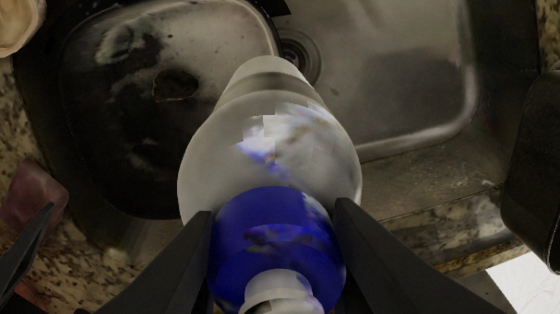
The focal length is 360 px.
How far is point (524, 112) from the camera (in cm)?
30.1
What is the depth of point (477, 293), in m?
0.391
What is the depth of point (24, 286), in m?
0.386
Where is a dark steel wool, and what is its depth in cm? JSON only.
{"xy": [162, 87], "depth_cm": 42.7}
